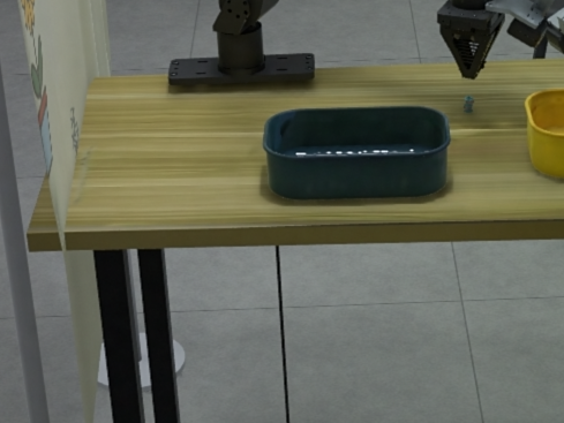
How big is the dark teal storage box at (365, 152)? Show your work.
Real size ~ 20.9 cm
Edges: (266, 155), (447, 150)
Size in the image = sqrt((447 - 266)**2 + (155 - 150)**2) = 181 px
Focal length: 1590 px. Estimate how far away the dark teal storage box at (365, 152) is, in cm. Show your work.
Distance = focal length * real size / size in the image = 1590 * 20.9 / 181 = 183.6 cm
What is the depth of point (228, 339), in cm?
296.5
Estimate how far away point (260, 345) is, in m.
2.943
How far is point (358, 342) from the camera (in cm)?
293.6
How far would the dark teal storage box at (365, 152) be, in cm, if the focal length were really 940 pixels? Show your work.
Distance = focal length * real size / size in the image = 940 * 20.9 / 181 = 108.5 cm
